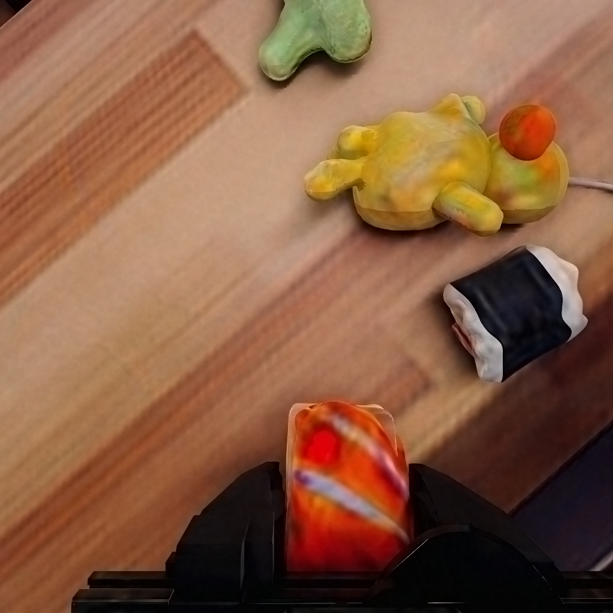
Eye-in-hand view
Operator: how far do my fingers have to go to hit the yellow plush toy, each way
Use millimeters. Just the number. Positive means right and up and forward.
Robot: 41, 92, 17
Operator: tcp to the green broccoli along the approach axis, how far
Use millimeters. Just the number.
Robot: 27
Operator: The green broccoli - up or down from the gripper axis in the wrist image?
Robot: up
